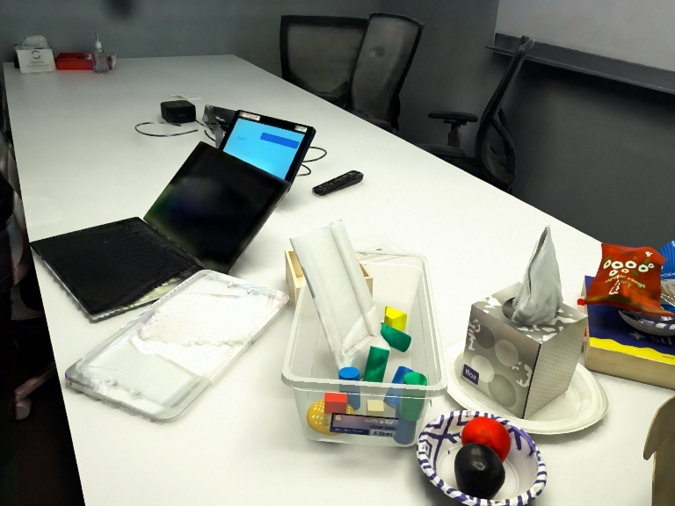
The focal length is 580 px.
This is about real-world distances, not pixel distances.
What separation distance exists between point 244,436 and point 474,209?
92.6 cm

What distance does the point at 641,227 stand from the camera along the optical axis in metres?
2.434

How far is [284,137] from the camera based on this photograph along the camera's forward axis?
141.0 cm

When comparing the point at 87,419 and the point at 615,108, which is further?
the point at 615,108

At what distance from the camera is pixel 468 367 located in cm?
84.8

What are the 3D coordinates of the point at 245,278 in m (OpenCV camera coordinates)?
(-0.176, 0.048, 1.116)

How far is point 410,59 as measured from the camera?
8.055ft

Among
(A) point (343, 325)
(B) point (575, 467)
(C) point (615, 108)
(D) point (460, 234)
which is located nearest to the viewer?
(B) point (575, 467)

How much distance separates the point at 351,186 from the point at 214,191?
46.8 centimetres

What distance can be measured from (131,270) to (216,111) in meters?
1.108

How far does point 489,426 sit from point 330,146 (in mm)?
1350

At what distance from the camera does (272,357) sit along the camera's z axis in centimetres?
89.8

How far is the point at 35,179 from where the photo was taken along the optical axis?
5.038ft

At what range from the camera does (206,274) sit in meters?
1.076

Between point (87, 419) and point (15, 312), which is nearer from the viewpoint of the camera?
point (87, 419)

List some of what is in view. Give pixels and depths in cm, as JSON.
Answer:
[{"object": "white packaging", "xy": [330, 255], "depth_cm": 86.6}, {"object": "tissue box", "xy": [493, 336], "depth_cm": 79.3}, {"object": "red chip bag", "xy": [624, 279], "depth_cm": 90.0}, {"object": "chair", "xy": [398, 58], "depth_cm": 259.2}, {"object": "plastic bin lid", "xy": [135, 374], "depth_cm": 83.7}, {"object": "black laptop", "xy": [115, 274], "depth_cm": 107.9}]

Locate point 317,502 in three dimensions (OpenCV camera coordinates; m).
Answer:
(-0.023, 0.284, 0.665)

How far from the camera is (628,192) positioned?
2458 mm
